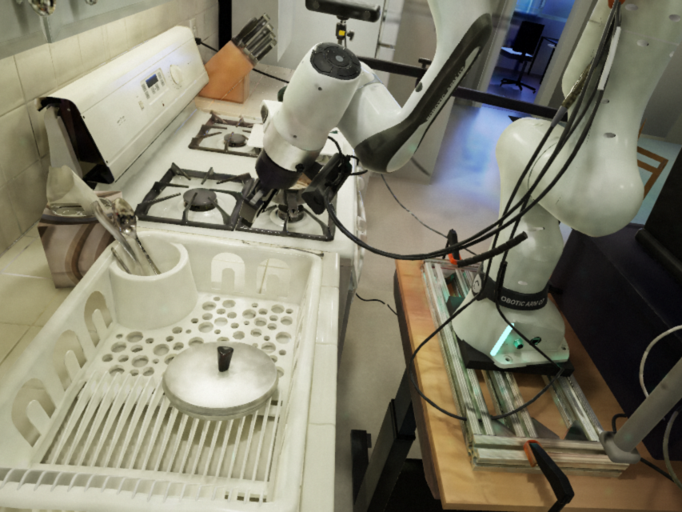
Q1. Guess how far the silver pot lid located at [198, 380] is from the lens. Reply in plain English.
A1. Close to 0.60 m.

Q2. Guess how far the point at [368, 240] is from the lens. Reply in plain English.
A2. Close to 2.74 m.

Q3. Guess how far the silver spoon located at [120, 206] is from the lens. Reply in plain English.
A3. Close to 0.73 m.

